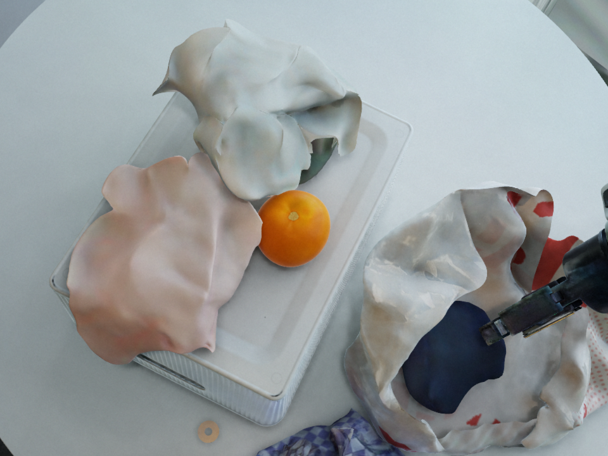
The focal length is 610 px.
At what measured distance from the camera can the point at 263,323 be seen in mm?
617

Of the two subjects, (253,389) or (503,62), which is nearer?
(253,389)

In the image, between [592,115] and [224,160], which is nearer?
[224,160]

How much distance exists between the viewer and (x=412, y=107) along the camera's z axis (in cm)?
91.9

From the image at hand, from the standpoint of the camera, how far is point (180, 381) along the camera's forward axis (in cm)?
72.1

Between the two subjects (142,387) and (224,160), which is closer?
(224,160)

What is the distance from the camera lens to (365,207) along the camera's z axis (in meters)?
0.67

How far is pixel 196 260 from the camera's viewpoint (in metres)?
0.58

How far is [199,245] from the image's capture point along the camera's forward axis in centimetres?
58.6

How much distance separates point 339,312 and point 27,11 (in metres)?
1.08

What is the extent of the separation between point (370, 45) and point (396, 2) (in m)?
0.10

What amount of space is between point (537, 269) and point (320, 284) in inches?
14.04

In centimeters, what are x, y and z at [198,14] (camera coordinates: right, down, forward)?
(-16.2, -32.8, 93.9)

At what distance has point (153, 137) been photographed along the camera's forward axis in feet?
2.21

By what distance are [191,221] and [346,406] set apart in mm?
318

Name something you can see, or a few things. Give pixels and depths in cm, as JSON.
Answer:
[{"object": "pink cloth", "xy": [199, 257], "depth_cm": 58.1}, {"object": "orange fruit", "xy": [299, 221], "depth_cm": 60.3}, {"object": "light grey cloth", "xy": [262, 100], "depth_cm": 59.0}]

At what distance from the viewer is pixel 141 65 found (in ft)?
2.93

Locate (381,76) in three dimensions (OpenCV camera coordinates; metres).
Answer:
(0.118, -0.231, 0.934)
